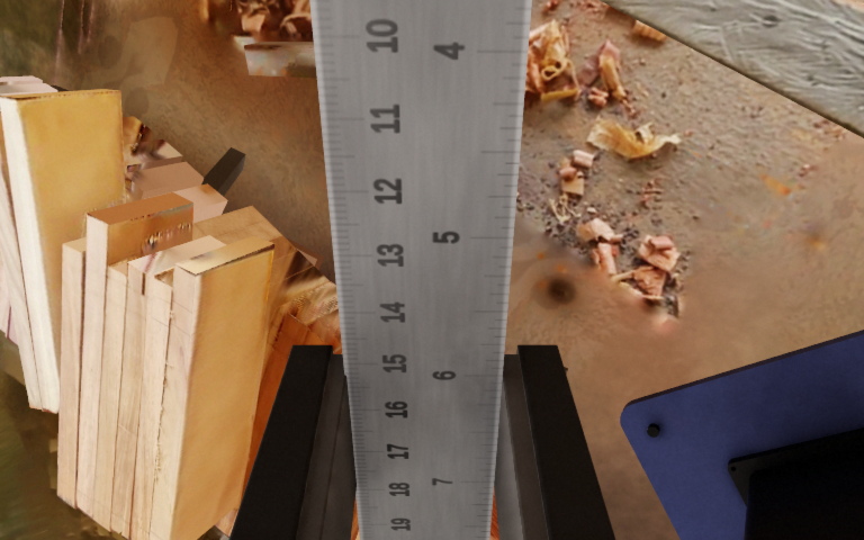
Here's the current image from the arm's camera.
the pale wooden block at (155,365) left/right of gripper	Left.
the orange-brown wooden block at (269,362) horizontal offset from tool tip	Left by 12.4 cm.
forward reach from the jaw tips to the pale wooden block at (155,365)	26.7 cm.
